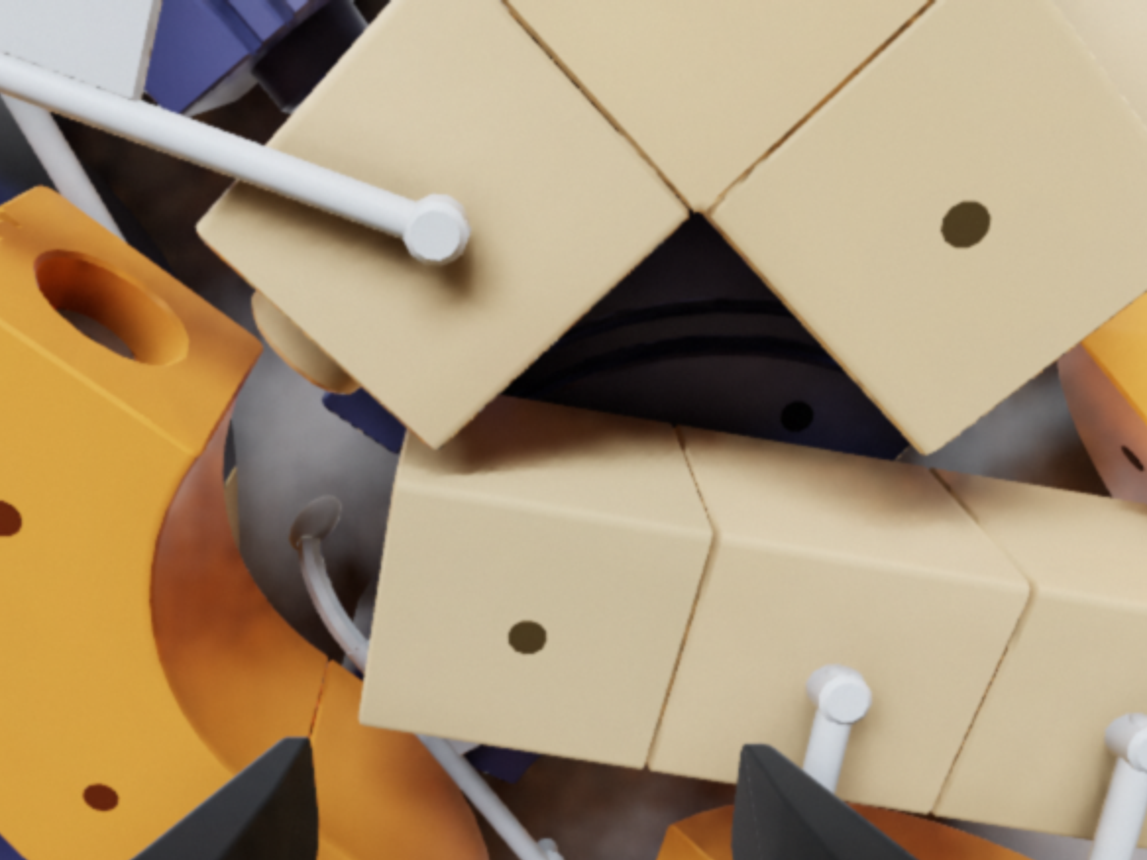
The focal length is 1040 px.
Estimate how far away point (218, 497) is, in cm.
14.3
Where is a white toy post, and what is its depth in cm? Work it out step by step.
Location: (103, 81)
Endpoints: (111, 133), (160, 7)
Size in the image = √((160 − 111)² + (133 − 7)²) = 135 px
True size ≈ 1.2 cm
Depth = focal length × true size ÷ size in the image = 1040 × 1.2 ÷ 135 = 9.2 cm
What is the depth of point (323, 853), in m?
0.132
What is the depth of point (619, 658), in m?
0.119
